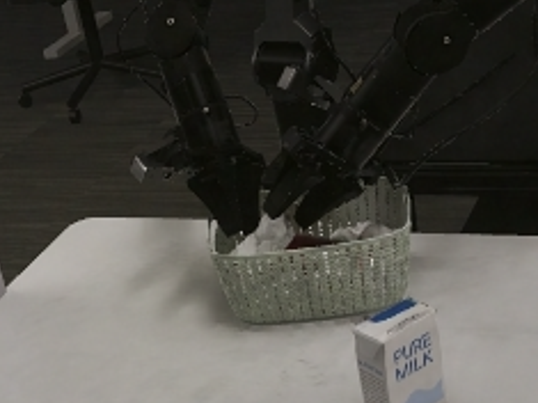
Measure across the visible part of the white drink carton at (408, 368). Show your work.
Physical span ≈ 7.3 cm
Opposite edges: (359, 374), (441, 364)
Apparent span = sqrt((441 - 359)^2 + (374 - 364)^2) = 83 px
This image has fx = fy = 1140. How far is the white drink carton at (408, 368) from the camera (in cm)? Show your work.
Depth = focal length * physical span / apparent span = 1140 * 7.3 / 83 = 100.3 cm
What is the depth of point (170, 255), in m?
1.411
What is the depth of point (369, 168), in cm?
117.6
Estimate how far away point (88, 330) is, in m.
1.293
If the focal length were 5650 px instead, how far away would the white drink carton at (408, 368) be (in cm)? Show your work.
Depth = focal length * physical span / apparent span = 5650 * 7.3 / 83 = 496.9 cm
